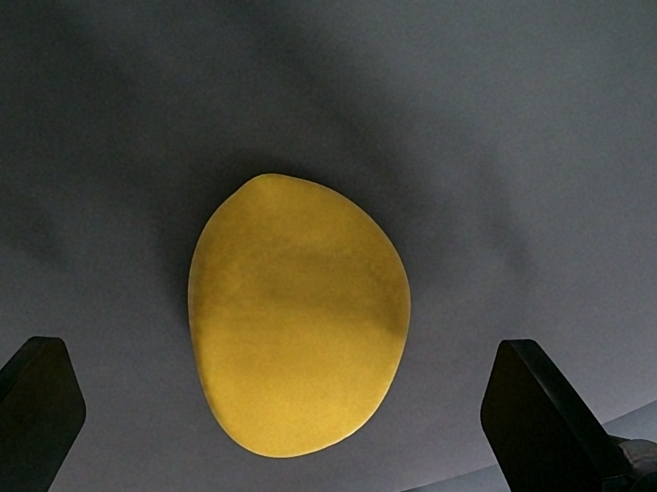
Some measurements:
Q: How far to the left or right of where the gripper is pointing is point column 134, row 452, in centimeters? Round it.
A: Left 9 centimetres.
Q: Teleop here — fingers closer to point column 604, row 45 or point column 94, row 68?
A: Point column 94, row 68.
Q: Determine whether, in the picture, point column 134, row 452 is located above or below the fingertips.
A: Below.
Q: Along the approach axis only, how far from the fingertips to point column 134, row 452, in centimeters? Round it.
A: Approx. 8 centimetres.
